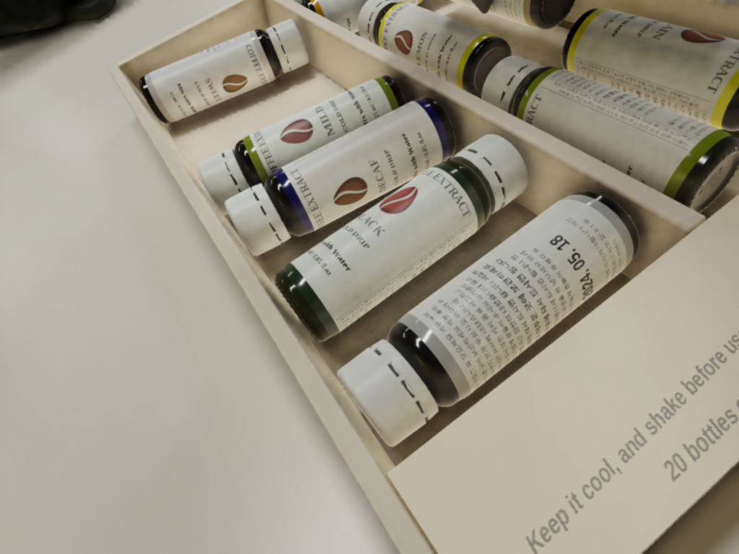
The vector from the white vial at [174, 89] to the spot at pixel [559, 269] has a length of 19.3 centimeters.
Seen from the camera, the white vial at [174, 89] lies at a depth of 21.9 centimeters.
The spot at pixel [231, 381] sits 14.0 centimeters from the camera.
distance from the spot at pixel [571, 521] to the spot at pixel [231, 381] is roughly 9.7 centimeters
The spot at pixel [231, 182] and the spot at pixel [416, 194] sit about 7.1 centimeters from each other.
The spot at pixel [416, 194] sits 13.1 centimeters from the camera.
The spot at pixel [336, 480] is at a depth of 11.6 centimeters.
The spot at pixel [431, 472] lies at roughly 8.8 centimeters from the camera.
